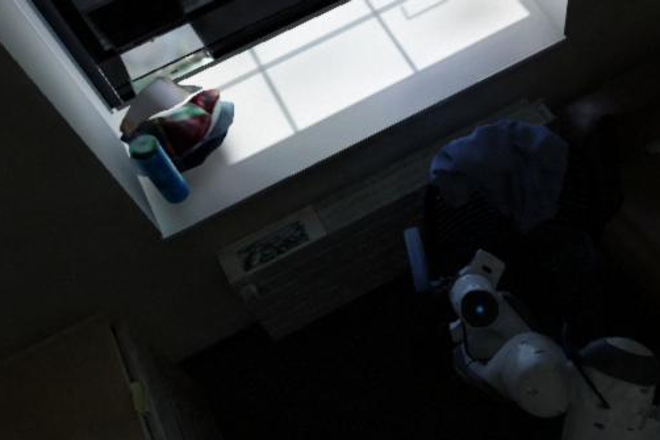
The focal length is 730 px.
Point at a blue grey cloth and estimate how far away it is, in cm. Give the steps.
Position in the image: (529, 188)
Edge pixels: (445, 145), (561, 190)
Apparent span = sqrt((561 - 445)^2 + (190 - 145)^2) = 124 px
Real span ≈ 32.0 cm
Depth = focal length * real span / apparent span = 730 * 32.0 / 124 = 188.4 cm
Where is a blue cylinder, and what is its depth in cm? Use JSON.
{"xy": [147, 158], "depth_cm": 177.4}
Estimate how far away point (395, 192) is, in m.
2.098
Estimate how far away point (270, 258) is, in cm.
206.9
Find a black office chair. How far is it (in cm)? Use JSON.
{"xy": [420, 244], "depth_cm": 187.9}
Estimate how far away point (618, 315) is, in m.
2.491
